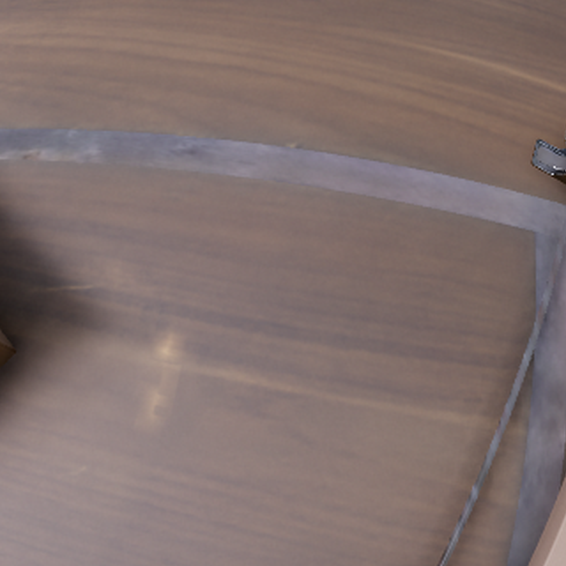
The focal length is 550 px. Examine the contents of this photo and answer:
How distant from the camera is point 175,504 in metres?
0.178

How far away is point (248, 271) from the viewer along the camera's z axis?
8.21 inches

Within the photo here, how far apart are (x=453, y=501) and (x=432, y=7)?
0.239m

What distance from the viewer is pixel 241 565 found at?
17.2 centimetres

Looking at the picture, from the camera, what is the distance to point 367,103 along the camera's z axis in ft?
0.784

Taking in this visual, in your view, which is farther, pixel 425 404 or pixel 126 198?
pixel 126 198

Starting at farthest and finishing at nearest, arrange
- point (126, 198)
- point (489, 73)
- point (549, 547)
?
point (489, 73), point (126, 198), point (549, 547)

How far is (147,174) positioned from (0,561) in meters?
0.167

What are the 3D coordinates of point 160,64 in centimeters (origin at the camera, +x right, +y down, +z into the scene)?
(-5.4, -10.6, 24.3)

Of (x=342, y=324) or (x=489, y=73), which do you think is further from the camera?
(x=489, y=73)

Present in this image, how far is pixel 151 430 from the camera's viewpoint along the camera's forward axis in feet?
0.611

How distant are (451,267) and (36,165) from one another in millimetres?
182

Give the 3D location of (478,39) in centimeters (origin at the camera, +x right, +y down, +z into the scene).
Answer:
(10.6, -12.8, 25.9)

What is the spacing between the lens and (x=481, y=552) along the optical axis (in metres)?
0.177

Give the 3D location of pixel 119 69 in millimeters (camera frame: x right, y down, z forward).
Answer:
(-74, -104, 242)

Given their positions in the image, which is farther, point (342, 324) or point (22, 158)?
point (22, 158)

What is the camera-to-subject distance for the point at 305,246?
213 millimetres

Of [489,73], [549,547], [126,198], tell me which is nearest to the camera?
[549,547]

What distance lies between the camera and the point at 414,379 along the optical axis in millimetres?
197

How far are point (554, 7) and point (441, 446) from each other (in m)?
0.261

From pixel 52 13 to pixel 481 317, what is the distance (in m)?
0.261

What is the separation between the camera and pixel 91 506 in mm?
175

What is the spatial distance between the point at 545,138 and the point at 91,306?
0.720ft
